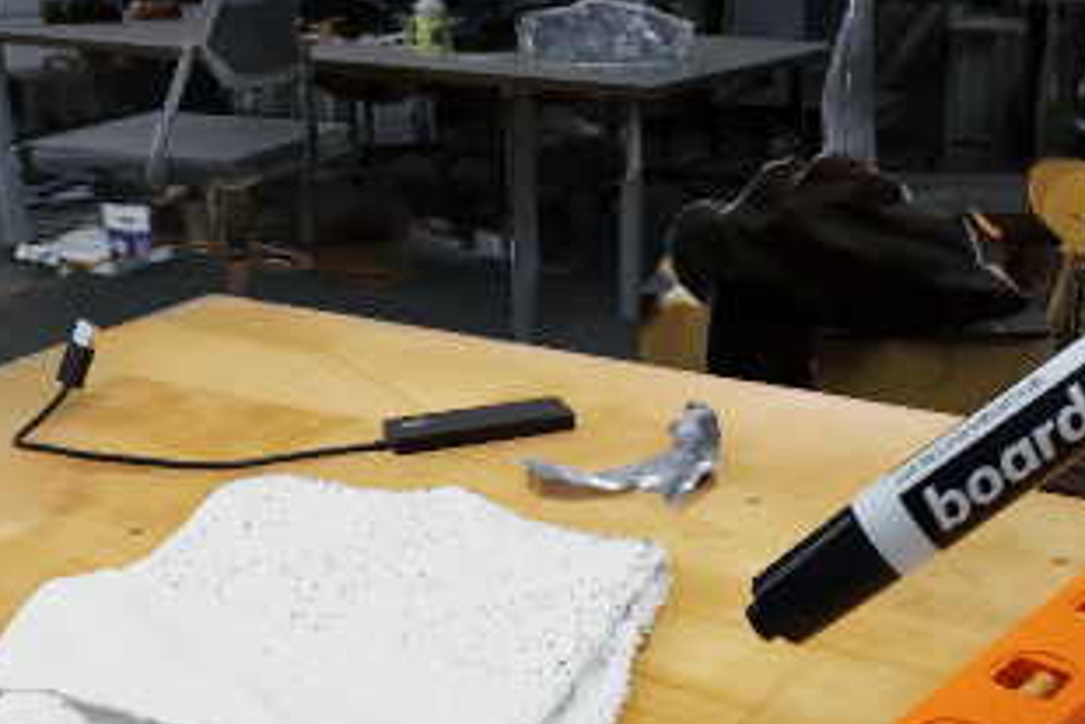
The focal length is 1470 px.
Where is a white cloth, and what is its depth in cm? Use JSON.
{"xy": [274, 634], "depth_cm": 52.2}
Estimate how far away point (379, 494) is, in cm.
61.5
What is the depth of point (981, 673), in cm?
49.2
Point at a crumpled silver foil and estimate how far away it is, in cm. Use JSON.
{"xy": [684, 456], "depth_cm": 69.7}
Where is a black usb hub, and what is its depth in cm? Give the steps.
Position in the image: (509, 421)
Endpoints: (388, 438), (573, 411)
Apparent span = √((573 − 388)² + (438 − 411)²) = 187 px
Real span ≈ 9.3 cm
Distance = focal length × real span / apparent span = 1470 × 9.3 / 187 = 73.1 cm
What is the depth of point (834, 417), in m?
0.769
